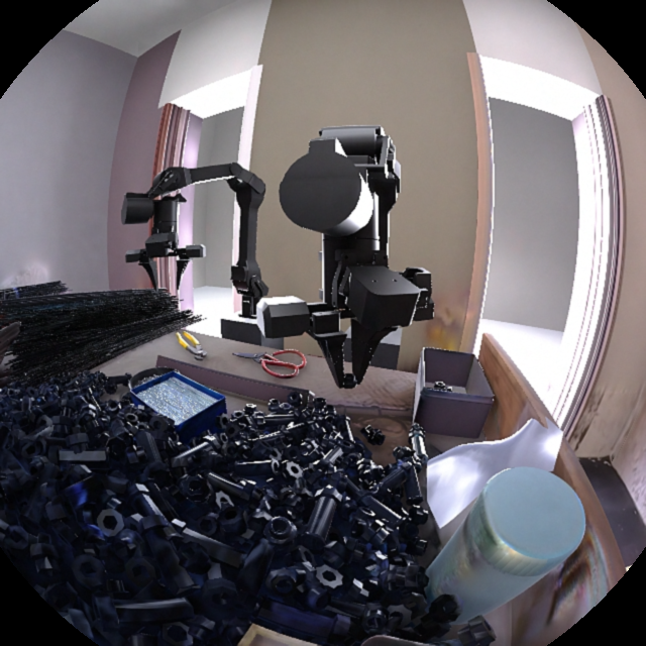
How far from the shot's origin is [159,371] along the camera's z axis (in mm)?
388

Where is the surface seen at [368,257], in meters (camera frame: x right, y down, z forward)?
(0.042, -0.060, 0.242)

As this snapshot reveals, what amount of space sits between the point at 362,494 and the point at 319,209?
0.21m

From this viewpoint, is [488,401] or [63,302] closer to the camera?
[488,401]

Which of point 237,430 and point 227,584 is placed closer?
point 227,584

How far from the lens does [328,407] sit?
33.8 centimetres

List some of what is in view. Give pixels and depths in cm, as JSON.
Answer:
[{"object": "white crumpled sheet", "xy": [466, 462], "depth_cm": 18.6}]

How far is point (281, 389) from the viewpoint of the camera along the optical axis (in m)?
0.36

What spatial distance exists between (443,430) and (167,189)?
0.65 meters

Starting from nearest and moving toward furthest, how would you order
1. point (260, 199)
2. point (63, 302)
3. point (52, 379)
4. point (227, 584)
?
point (227, 584) < point (52, 379) < point (63, 302) < point (260, 199)

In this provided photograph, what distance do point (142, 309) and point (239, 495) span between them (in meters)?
0.63

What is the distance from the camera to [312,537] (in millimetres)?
120

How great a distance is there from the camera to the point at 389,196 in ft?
1.48

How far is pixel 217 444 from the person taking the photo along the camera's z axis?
9.01 inches

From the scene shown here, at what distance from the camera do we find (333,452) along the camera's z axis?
9.33 inches

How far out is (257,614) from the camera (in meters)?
0.07

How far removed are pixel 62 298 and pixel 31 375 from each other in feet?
0.85

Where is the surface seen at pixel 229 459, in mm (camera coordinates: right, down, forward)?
(-83, 122, 211)
